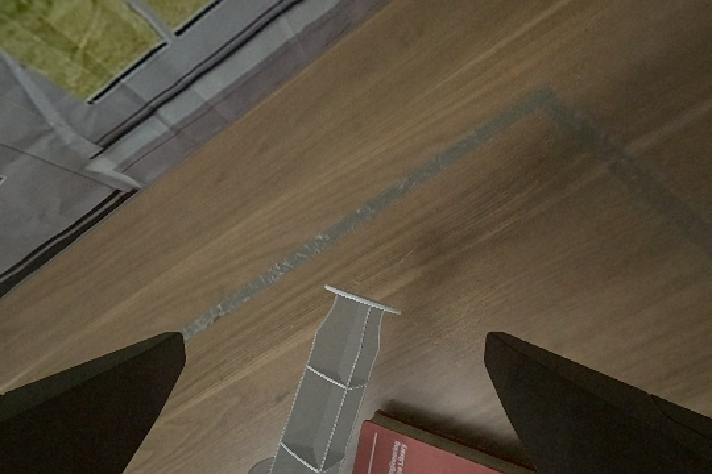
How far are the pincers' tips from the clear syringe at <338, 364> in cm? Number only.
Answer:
10.9
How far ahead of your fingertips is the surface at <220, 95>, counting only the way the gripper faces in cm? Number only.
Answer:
37.1
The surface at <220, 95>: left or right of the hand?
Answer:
left
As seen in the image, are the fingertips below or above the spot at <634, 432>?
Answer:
above
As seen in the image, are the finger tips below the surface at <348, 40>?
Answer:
yes
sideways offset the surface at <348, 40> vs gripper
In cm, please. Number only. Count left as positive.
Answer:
-0.5
